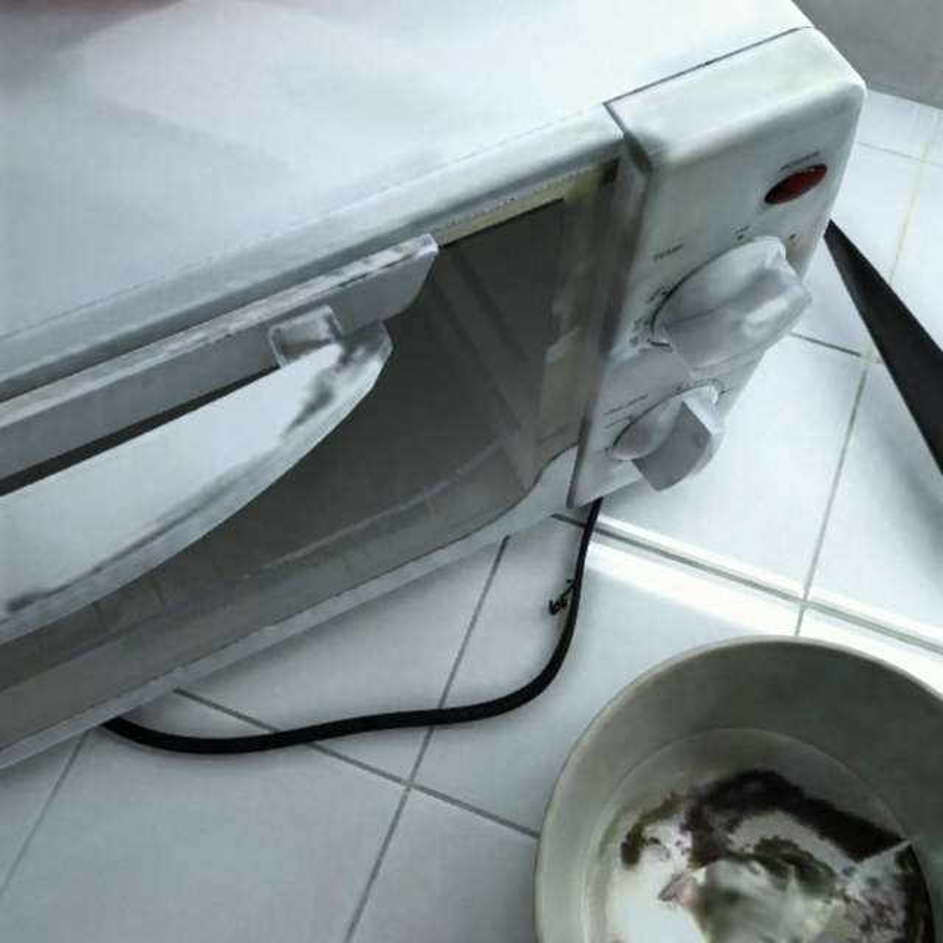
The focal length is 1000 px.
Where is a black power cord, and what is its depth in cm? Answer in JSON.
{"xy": [237, 747], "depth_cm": 34.2}
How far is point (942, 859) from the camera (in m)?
0.306
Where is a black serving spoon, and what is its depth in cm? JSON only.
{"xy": [914, 342], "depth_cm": 37.4}
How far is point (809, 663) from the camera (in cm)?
29.9
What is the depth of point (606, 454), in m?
0.326
